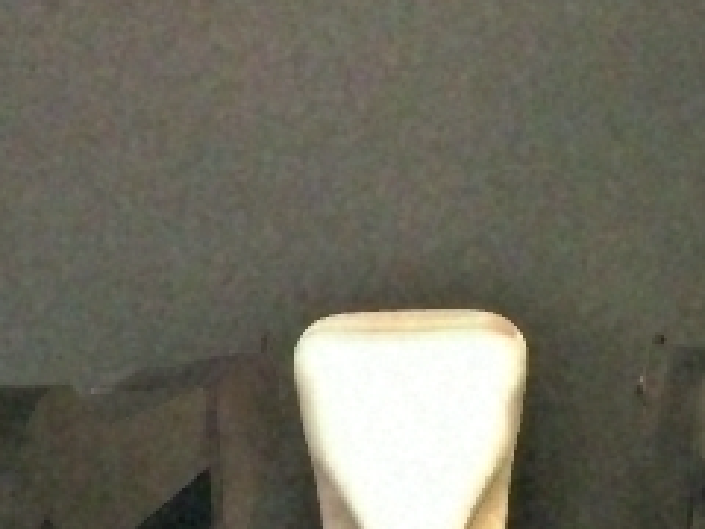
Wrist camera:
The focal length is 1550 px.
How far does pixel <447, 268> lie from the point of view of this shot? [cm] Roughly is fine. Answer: Around 22 centimetres.
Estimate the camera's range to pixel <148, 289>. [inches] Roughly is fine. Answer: It's 9 inches away.
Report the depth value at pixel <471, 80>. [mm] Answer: Estimated at 221 millimetres.
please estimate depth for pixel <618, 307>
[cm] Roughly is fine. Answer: The camera is 22 centimetres from pixel <618, 307>.
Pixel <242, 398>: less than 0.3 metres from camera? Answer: Yes
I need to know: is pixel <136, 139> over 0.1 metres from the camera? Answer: Yes
